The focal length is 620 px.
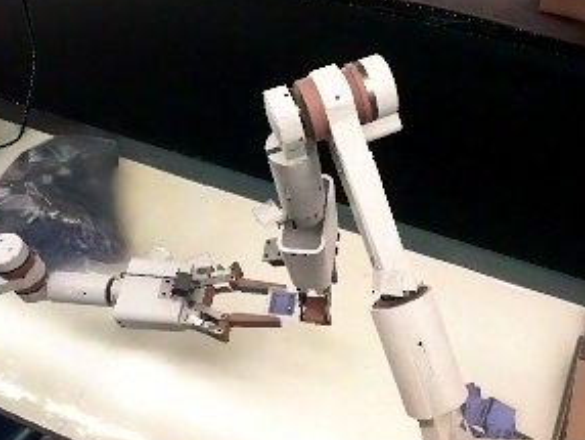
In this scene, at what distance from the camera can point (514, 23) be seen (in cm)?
114.9

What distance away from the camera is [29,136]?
115.1cm

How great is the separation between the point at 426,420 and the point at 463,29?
2.917ft

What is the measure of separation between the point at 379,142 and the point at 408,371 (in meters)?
0.641

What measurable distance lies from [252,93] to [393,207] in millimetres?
355

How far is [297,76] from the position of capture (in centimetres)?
115.7

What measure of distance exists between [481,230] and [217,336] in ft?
1.431

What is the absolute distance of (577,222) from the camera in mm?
915

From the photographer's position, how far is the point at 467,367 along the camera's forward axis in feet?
2.662

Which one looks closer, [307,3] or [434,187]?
[434,187]

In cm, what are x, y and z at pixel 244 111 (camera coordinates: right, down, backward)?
(-8.1, -19.0, -112.8)

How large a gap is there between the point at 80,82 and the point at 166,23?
205 mm

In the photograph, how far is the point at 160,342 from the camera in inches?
35.41

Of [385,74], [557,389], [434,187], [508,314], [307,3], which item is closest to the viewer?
[385,74]

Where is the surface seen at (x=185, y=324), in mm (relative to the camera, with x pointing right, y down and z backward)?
(-130, 129, -770)

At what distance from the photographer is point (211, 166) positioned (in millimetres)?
1061

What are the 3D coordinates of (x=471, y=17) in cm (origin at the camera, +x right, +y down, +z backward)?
(34.2, -38.4, -117.2)

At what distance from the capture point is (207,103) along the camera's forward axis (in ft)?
3.773

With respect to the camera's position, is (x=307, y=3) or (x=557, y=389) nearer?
(x=557, y=389)

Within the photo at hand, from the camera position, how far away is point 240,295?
3.024ft

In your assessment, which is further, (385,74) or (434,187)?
(434,187)

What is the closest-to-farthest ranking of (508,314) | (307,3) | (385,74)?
(385,74), (508,314), (307,3)

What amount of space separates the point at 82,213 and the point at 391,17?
67.8 centimetres
